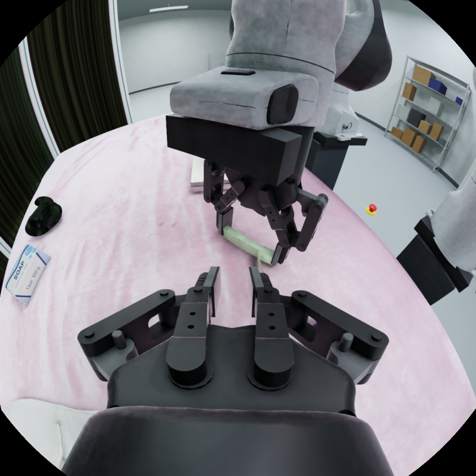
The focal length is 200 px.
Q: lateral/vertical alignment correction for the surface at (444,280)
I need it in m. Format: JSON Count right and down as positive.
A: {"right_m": 0.40, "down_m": 0.07}
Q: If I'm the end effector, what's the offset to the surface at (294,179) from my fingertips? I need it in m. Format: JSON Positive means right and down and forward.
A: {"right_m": 0.05, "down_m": -0.08, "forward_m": 0.04}
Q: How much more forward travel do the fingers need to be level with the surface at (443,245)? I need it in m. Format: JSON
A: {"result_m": 0.09}
